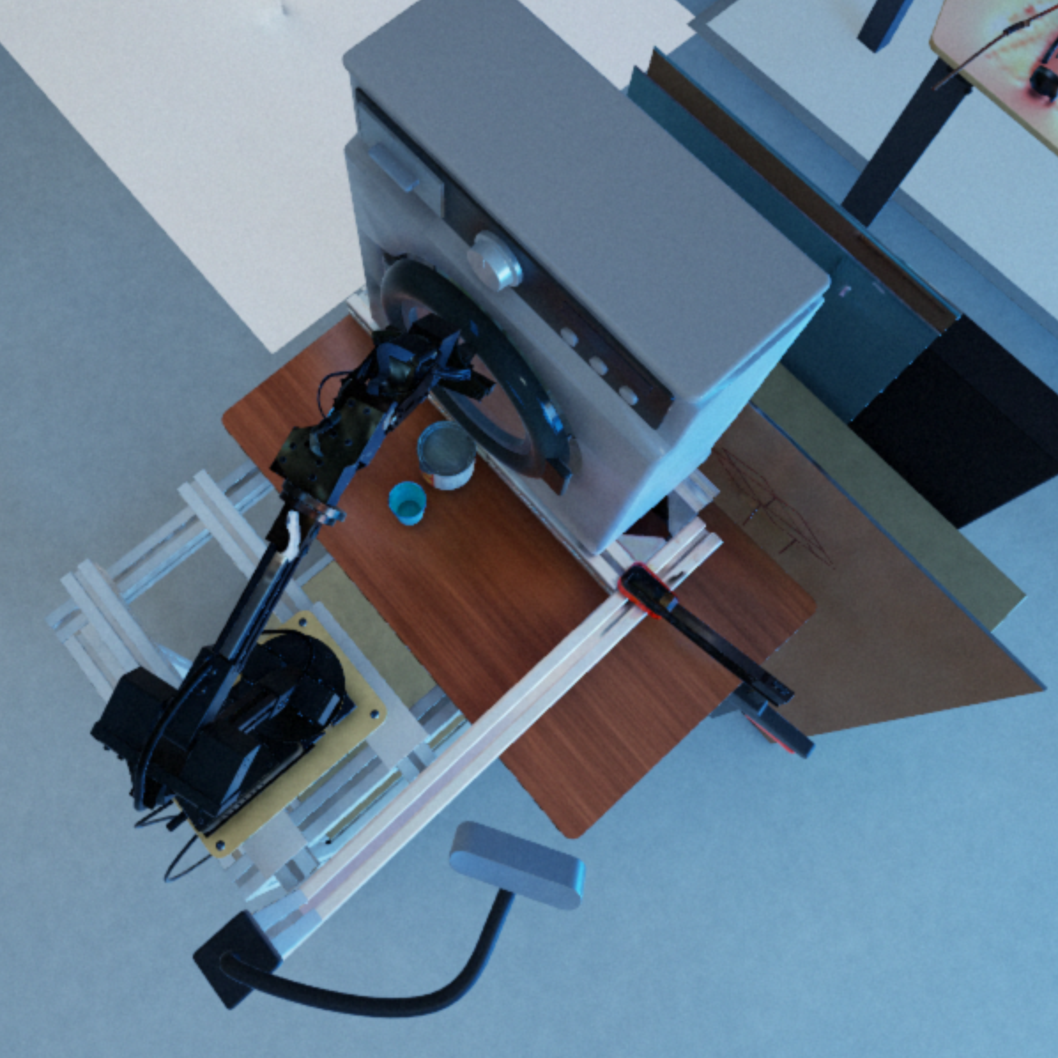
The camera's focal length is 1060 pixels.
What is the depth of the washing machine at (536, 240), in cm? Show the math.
Real span: about 41.9 cm
Opposite edges: (347, 51), (725, 429)
Span in the image = sqrt((725 - 347)^2 + (429 - 51)^2) = 535 px
Distance from the camera = focal length * real span / span in the image = 1060 * 41.9 / 535 = 83.0 cm
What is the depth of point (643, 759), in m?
1.095
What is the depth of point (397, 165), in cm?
84.4
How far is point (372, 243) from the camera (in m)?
1.022
